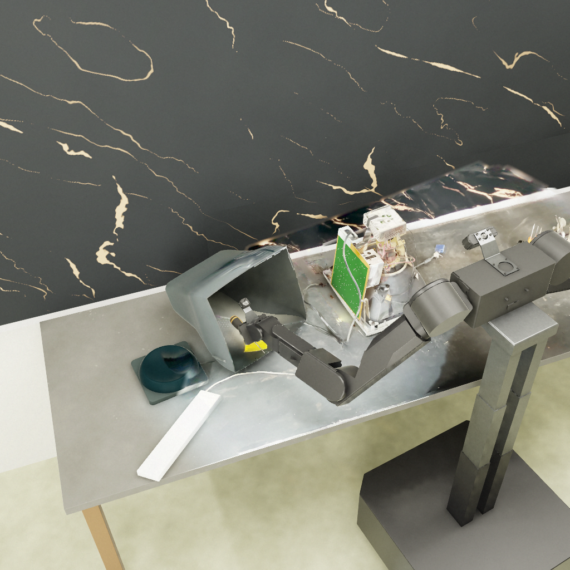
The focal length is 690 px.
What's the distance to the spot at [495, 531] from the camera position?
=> 2.37 m
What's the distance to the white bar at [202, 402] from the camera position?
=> 2.14 m
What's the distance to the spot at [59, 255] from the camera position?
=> 2.30 m
